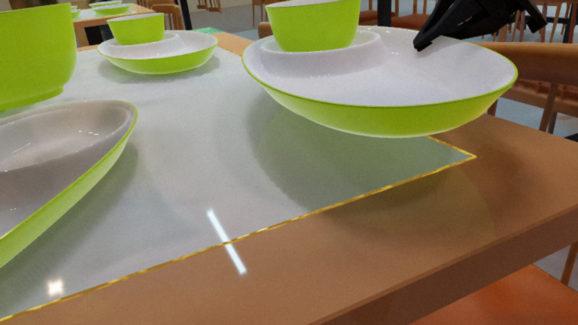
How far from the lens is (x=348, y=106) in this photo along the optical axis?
9.30 inches

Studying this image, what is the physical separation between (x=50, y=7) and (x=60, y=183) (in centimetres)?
12.5

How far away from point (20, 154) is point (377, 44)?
369 mm

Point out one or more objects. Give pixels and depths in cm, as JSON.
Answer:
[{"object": "oval plate", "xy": [405, 100], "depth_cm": 32.0}]

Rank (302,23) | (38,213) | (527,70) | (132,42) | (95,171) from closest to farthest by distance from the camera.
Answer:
(38,213)
(95,171)
(302,23)
(527,70)
(132,42)

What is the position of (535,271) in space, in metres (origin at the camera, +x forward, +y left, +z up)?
(0.618, -0.368, -0.163)

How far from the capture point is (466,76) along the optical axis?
33.6cm

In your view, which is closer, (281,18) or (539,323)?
(281,18)

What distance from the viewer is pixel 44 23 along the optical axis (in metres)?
0.292

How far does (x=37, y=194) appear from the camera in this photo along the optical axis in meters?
0.291

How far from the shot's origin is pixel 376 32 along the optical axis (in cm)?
50.7

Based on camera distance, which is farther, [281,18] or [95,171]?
[281,18]

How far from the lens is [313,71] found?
42.3 cm

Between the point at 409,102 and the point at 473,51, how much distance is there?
85mm

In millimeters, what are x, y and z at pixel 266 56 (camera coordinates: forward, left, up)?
(459, 25, 117)

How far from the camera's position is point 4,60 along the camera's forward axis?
281 mm

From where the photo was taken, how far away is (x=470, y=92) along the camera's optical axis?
0.312 m

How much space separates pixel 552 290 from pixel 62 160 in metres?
0.633
